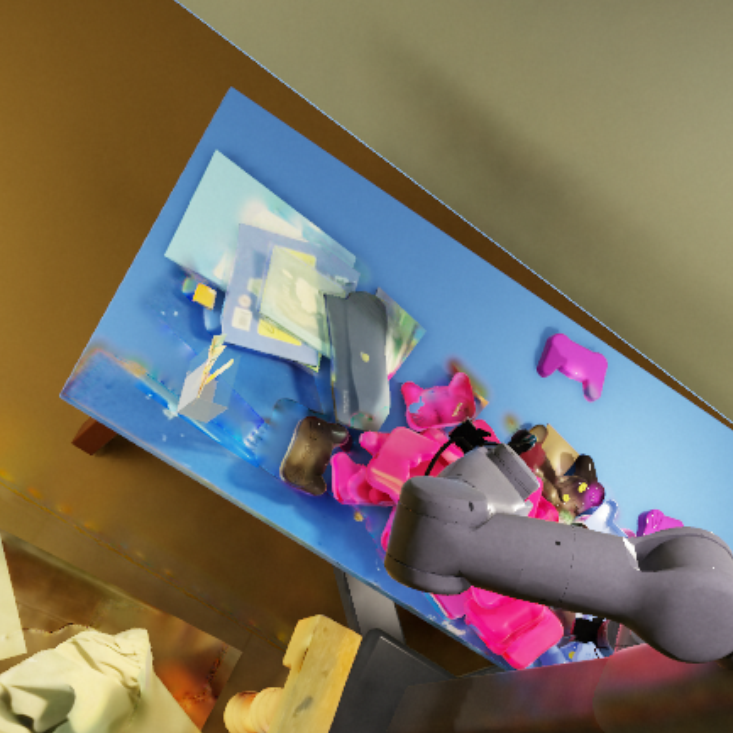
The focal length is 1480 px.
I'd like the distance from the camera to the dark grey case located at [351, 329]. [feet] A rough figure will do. 8
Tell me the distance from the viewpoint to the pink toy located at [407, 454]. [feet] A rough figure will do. 8
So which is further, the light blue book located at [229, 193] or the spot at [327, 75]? spot at [327, 75]
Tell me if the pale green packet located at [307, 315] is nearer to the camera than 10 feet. yep
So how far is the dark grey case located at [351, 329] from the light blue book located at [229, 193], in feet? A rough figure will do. 1
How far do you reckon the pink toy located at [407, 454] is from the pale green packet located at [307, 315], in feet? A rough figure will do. 1
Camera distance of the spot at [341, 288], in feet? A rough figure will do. 8
